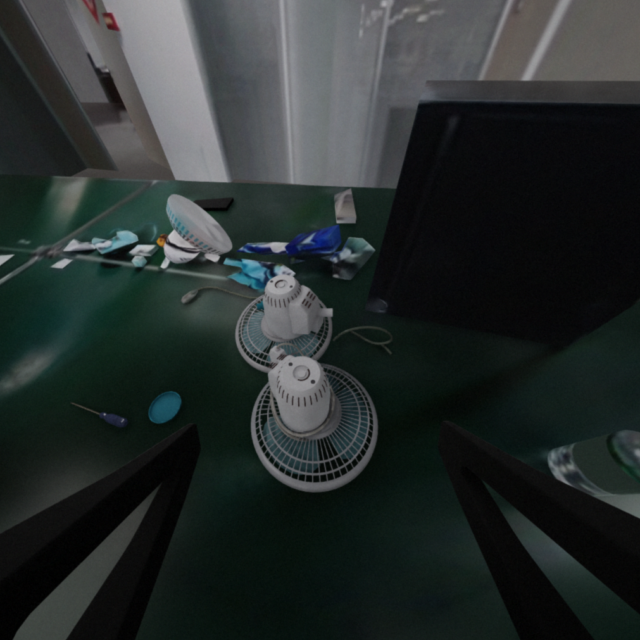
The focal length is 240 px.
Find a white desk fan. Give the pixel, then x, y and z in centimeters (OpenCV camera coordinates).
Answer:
(193, 228), at (-33.6, -24.1, 56.6)

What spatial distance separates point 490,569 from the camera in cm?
8.4

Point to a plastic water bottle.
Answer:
(620, 475)

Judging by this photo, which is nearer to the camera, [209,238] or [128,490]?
[128,490]

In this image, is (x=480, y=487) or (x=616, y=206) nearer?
(x=480, y=487)

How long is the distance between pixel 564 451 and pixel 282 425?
435 millimetres

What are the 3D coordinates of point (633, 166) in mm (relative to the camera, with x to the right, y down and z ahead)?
(380, -194, 312)

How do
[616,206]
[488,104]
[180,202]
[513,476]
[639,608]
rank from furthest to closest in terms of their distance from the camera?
[180,202], [616,206], [488,104], [513,476], [639,608]

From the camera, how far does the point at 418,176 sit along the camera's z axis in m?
0.36

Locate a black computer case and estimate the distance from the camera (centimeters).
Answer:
(575, 166), 32.1 centimeters

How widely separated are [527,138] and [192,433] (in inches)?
18.30

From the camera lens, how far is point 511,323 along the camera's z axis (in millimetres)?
562

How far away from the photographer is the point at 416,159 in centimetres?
34.1

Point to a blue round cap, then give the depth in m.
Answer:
(168, 404), 0.459 m

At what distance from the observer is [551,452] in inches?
17.53

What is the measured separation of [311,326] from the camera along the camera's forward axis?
48.0 centimetres

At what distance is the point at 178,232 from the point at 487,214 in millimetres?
670

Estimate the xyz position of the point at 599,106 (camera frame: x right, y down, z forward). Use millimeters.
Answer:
(308, -242, 273)

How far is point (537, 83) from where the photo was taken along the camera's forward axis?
364 millimetres

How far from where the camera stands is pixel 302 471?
382mm

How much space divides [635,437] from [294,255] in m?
0.69
